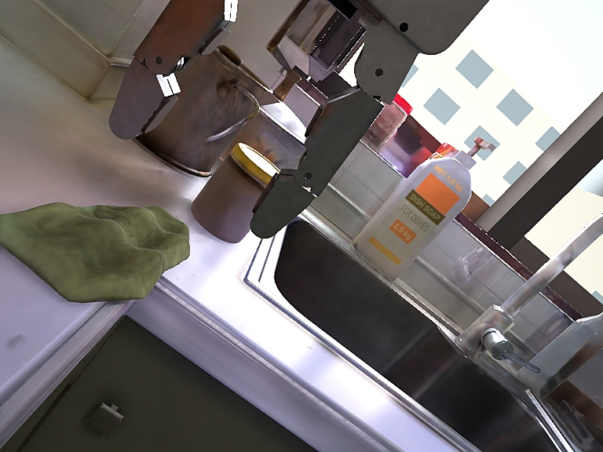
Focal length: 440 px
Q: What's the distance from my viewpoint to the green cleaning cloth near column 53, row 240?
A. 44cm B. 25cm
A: B
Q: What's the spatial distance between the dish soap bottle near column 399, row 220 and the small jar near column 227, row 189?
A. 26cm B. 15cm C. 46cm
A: C
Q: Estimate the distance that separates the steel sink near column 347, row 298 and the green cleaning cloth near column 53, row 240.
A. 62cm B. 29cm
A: A
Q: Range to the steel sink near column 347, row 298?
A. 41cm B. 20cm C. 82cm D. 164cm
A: C
